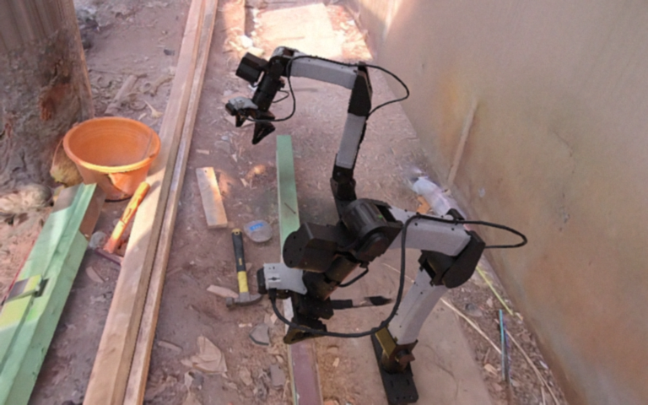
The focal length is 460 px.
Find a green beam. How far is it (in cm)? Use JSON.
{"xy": [30, 329], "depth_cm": 96.0}
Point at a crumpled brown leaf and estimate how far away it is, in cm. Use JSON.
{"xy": [208, 361], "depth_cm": 105.7}
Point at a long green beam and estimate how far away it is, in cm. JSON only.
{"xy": [283, 167], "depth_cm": 152.1}
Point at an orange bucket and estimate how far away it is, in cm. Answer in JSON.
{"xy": [107, 138], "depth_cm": 145.5}
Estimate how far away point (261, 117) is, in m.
1.324
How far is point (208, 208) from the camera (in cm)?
142.6
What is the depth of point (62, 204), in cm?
125.0
